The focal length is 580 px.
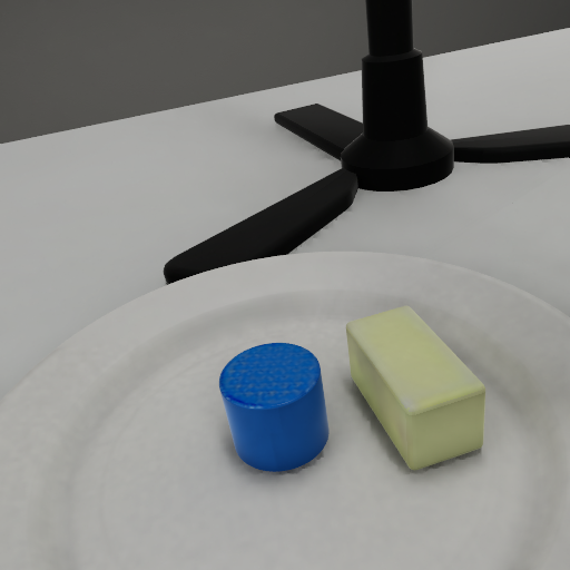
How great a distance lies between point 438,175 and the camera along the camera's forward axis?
29.6cm

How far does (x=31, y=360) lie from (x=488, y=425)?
0.16 m

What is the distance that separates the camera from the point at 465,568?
0.392ft

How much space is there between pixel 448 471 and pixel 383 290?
2.94 inches

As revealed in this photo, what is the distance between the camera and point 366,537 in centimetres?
12.8

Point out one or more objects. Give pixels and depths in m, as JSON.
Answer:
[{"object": "blue block", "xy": [279, 431], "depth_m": 0.139}, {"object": "pale yellow block", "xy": [386, 354], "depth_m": 0.148}]

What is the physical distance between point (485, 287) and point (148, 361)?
0.11 metres

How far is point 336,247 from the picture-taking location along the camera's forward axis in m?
0.25

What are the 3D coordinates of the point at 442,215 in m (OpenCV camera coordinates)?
(0.071, -0.031, 0.264)

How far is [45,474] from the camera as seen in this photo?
152 millimetres

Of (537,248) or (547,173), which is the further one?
(547,173)

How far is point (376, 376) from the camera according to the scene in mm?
147

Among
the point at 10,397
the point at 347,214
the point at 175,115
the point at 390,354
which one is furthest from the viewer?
the point at 175,115

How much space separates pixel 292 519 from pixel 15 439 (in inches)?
3.12

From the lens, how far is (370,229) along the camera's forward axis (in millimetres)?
262

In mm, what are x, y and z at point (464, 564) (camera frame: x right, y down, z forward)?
(37, 58, 120)

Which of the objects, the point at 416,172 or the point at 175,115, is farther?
the point at 175,115

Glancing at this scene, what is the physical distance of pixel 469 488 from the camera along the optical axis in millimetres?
135
